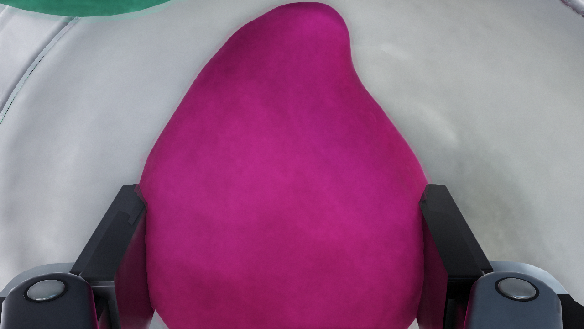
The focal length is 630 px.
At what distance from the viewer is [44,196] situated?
14.5cm

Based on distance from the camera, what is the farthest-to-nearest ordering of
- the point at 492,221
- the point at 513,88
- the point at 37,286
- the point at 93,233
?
the point at 492,221 → the point at 513,88 → the point at 93,233 → the point at 37,286

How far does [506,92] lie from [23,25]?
99 millimetres

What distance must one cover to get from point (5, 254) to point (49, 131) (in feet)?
0.095

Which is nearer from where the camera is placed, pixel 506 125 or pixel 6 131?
pixel 6 131

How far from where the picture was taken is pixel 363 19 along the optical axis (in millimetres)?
139

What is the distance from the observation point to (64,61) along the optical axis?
12.4 centimetres

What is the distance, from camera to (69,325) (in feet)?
0.261

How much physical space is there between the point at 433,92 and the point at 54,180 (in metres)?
0.091

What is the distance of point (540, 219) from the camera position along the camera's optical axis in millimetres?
149

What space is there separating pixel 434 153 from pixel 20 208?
3.93 inches

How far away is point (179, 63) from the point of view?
0.147 m

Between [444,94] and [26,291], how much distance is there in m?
0.102

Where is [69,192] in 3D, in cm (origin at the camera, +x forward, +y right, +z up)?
(15.0, -5.3, -0.7)

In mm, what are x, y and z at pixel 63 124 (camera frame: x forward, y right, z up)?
(139, -50, 9)

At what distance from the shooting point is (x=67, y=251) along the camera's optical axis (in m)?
0.155

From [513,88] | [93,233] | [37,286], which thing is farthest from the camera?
[513,88]

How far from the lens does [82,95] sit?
137mm

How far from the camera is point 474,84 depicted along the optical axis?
142mm

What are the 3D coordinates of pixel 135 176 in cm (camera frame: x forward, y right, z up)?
(16.2, -4.0, -0.3)

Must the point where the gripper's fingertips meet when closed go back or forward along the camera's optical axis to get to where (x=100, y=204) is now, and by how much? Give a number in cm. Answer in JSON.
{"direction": "forward", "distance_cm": 2.3}

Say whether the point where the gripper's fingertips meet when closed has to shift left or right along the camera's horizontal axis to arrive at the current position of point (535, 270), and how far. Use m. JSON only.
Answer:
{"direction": "right", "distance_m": 0.041}

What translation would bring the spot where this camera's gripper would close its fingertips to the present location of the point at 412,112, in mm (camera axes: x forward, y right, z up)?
(21, 32, 25)

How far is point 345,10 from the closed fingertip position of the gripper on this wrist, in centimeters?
4.7

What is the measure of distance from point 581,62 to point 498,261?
0.039 meters

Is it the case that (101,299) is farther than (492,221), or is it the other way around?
(492,221)

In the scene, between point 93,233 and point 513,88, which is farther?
point 513,88
